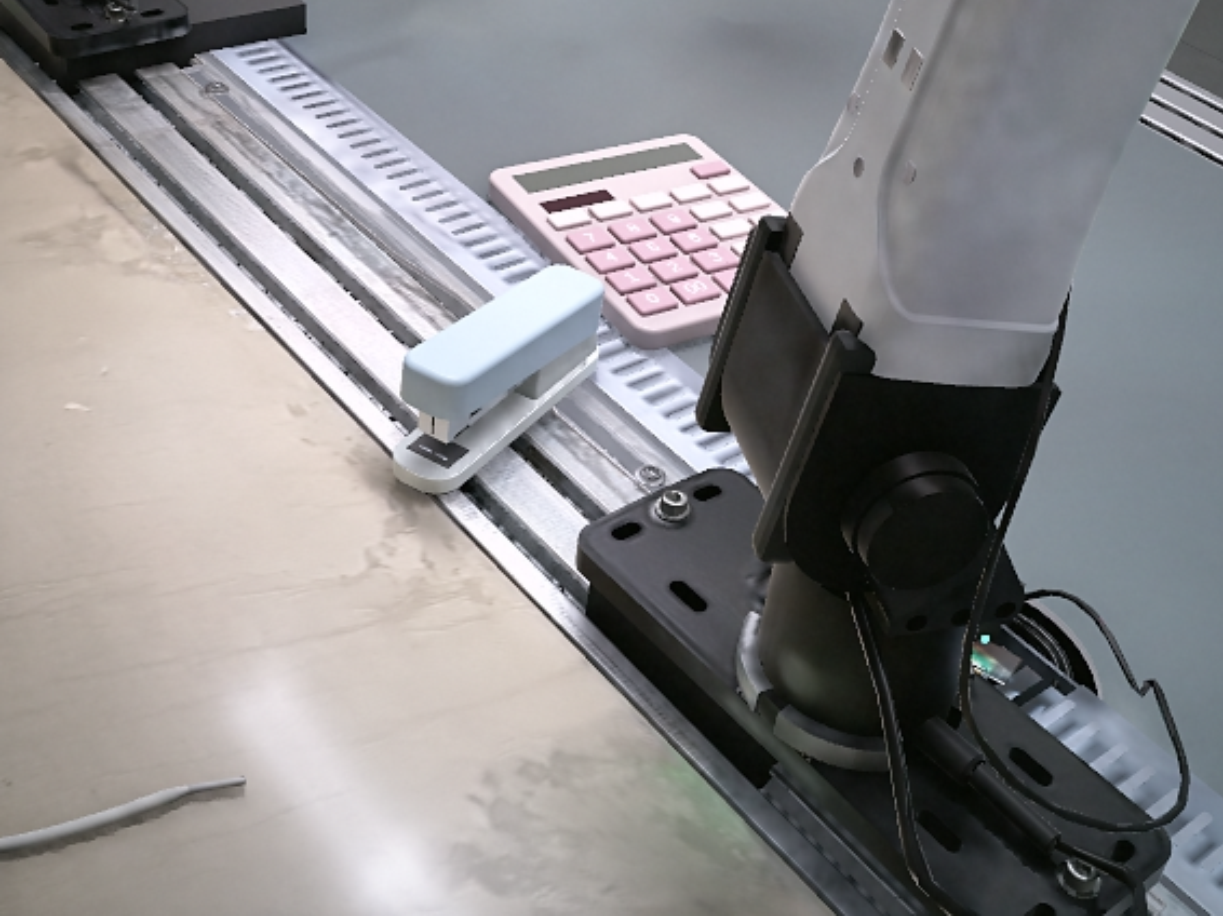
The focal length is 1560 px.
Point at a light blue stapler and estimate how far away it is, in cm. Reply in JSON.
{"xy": [480, 392], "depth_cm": 55.0}
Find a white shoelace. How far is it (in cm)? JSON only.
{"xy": [59, 830], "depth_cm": 42.7}
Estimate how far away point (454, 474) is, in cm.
55.9
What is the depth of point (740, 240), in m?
0.711
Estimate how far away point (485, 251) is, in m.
0.696
